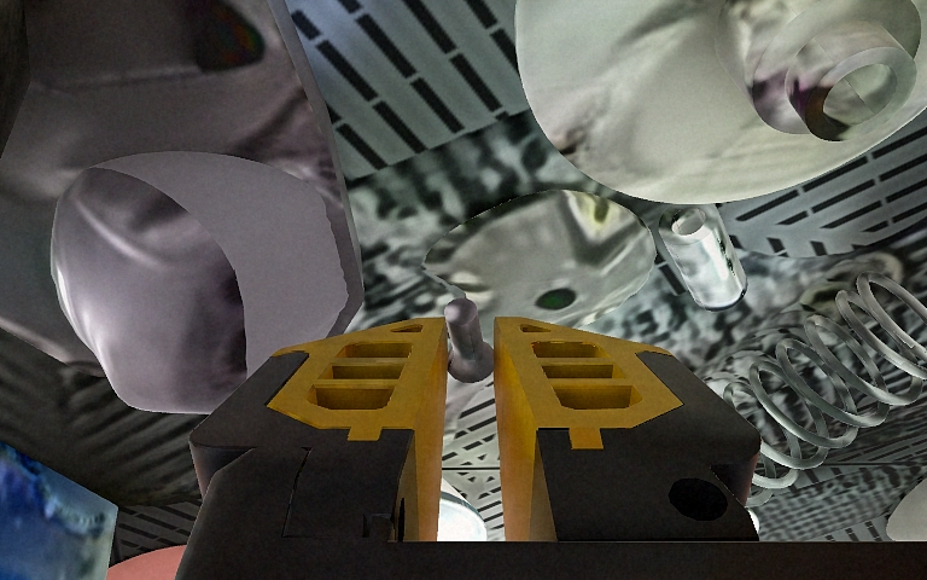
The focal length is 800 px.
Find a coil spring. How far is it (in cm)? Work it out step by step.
Position in the image: (809, 398)
Edges: (780, 340), (856, 433)
Apparent size = sqrt((856 - 780)^2 + (433 - 340)^2) = 120 px
Physical size: about 5.8 cm
Distance from the camera = focal length * physical size / apparent size = 800 * 5.8 / 120 = 38.7 cm
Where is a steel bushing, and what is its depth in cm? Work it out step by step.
Position in the image: (712, 288)
Edges: (677, 268), (731, 241)
Apparent size = sqrt((731 - 677)^2 + (268 - 241)^2) = 60 px
Physical size: about 2.3 cm
Distance from the camera = focal length * physical size / apparent size = 800 * 2.3 / 60 = 30.7 cm
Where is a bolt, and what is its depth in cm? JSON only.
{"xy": [468, 363], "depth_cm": 15.2}
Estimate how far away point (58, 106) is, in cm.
22.6
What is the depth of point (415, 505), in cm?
9.6
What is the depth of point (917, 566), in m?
0.07
